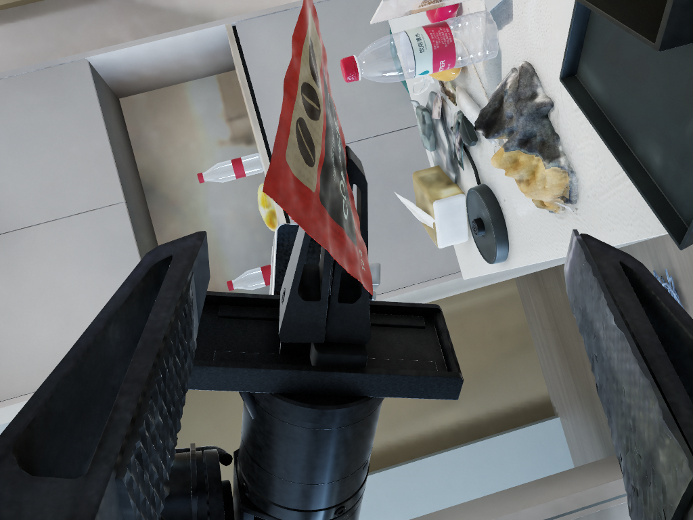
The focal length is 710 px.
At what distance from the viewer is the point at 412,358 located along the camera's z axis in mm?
276

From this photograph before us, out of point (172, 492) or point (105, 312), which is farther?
point (172, 492)

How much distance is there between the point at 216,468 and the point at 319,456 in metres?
0.060

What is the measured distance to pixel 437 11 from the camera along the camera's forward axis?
3.431 feet

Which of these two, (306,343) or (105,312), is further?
(306,343)

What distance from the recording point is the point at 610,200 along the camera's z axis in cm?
75.0

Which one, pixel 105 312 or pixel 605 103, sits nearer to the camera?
pixel 105 312

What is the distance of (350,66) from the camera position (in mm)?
911

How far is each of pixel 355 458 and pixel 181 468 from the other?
0.079 meters

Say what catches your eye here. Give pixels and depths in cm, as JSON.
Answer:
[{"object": "white tube", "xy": [468, 111], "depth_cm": 107.3}, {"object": "coffee packet", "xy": [327, 202], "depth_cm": 18.7}, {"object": "clear water bottle", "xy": [455, 47], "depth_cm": 91.2}]

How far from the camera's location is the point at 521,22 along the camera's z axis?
84.6cm

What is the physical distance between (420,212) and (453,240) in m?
0.079

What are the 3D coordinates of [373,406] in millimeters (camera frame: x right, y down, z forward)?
(10, 55, 268)

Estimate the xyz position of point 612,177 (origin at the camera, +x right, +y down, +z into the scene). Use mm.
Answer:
(274, -85, 733)

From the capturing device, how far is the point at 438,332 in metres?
0.290

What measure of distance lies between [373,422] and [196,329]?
7.11 inches

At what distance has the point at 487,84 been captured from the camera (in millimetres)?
1014

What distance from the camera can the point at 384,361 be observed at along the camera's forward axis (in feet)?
0.886
